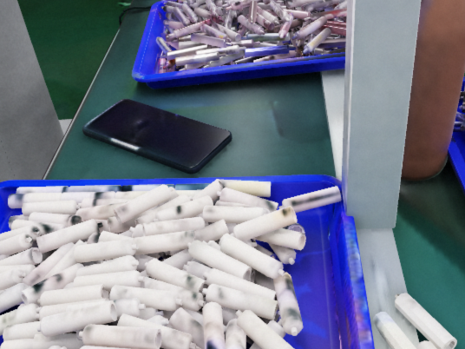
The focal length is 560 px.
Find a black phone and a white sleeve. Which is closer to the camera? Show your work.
Black phone: at (127, 128), depth ≈ 64.1 cm
White sleeve: at (67, 324), depth ≈ 37.1 cm
Comparison: 37.1 < 64.1
Closer: white sleeve
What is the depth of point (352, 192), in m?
0.456
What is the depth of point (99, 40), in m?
2.724
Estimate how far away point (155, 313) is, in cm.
39.3
